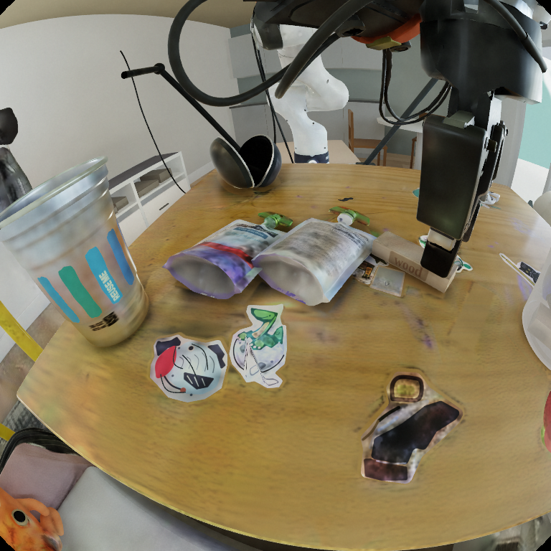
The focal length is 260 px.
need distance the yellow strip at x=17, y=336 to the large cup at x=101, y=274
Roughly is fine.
Approx. 0.92 m.
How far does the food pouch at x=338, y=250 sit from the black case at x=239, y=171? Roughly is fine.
Approx. 0.20 m.
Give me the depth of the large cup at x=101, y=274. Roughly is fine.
Approx. 0.14 m.
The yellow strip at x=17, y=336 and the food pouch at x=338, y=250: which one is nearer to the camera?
The food pouch.
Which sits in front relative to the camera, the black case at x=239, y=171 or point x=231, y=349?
Point x=231, y=349.
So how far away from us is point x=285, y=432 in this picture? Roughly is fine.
Approx. 0.12 m.
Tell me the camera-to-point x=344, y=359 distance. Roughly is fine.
Approx. 0.15 m.
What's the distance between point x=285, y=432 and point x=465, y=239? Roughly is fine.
Approx. 0.20 m.
